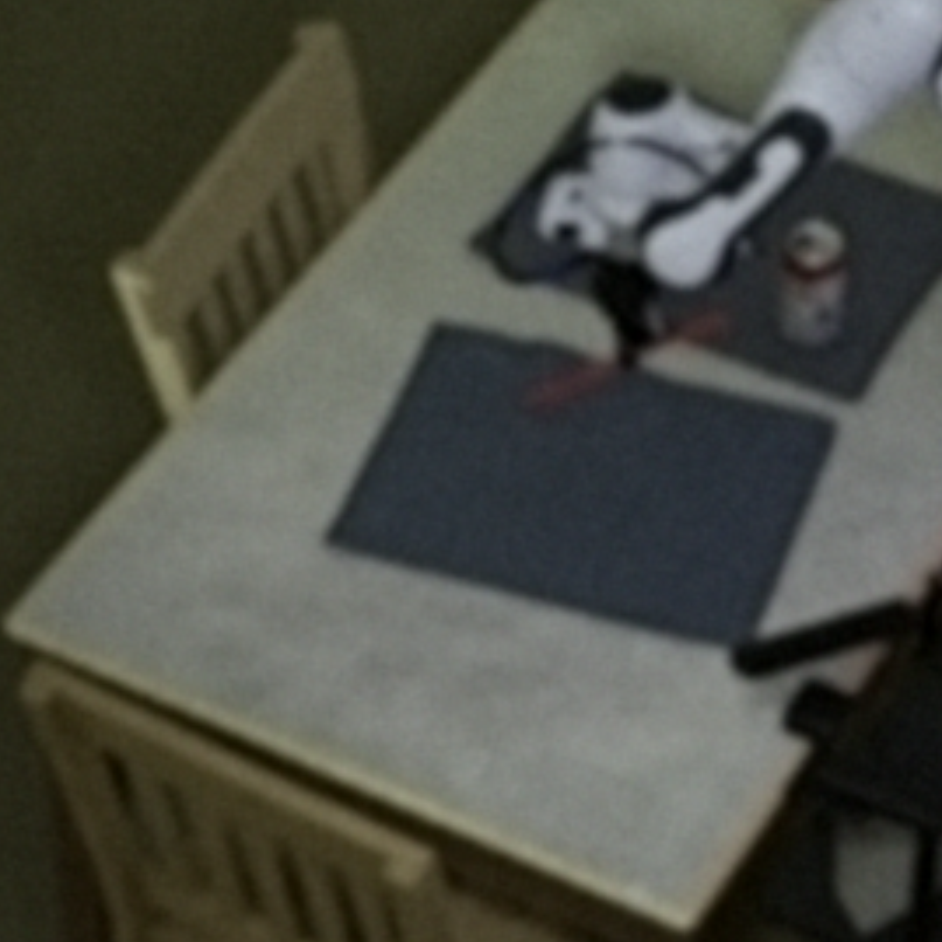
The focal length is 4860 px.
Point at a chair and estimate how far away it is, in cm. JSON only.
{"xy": [316, 901], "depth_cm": 448.6}
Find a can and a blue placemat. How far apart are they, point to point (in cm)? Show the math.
Can: pixel (817, 299), depth ≈ 485.5 cm
Blue placemat: pixel (712, 485), depth ≈ 477.4 cm
Offset across the image ≈ 21.3 cm
Depth offset = 485.5 − 477.4 = 8.1 cm
Total distance = √(offset across the image² + depth offset²) = √(21.3² + 8.1²) = 22.8 cm
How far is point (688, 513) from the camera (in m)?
4.747
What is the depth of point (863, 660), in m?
4.614
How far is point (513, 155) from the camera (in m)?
5.119
